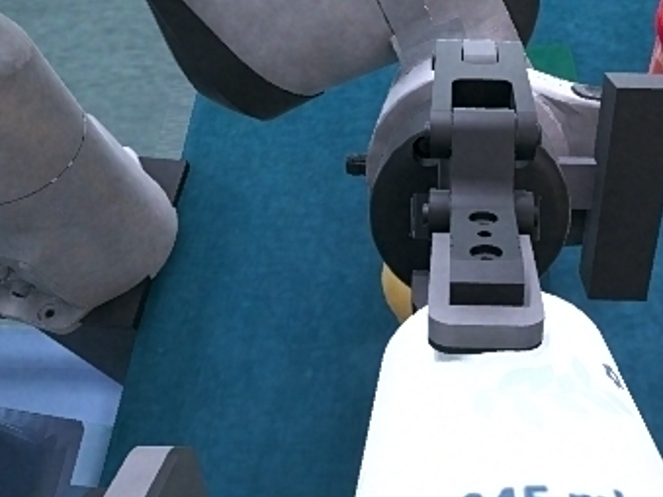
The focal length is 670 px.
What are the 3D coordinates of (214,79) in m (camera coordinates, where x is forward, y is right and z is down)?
(0.338, -0.052, -0.080)

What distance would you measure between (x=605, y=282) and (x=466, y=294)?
0.169 m

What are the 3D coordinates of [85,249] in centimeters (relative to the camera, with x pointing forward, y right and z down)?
(56.9, -18.6, 0.2)

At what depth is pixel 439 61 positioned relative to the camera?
0.177 meters

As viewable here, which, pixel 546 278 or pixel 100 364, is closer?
pixel 546 278

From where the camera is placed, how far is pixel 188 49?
1.082 ft

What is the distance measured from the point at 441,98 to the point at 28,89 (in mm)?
379

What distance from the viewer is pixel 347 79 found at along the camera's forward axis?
0.354 meters

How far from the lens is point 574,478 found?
0.303 ft

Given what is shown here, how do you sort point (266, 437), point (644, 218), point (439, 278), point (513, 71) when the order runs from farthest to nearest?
point (266, 437) > point (644, 218) > point (513, 71) > point (439, 278)

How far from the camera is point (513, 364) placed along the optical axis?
115 mm

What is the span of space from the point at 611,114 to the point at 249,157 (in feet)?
1.562

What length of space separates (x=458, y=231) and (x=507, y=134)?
0.092 feet

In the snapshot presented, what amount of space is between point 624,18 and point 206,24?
0.550m

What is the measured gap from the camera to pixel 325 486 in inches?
20.34

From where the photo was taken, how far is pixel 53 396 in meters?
0.983

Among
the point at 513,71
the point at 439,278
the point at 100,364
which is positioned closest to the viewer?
the point at 439,278

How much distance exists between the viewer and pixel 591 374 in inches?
4.58

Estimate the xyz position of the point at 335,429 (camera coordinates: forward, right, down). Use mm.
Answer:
(536, 6, 144)

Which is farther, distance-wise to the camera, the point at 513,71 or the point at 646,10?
the point at 646,10

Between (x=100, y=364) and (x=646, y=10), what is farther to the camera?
(x=100, y=364)

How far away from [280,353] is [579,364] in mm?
470

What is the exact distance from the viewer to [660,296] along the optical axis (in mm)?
542
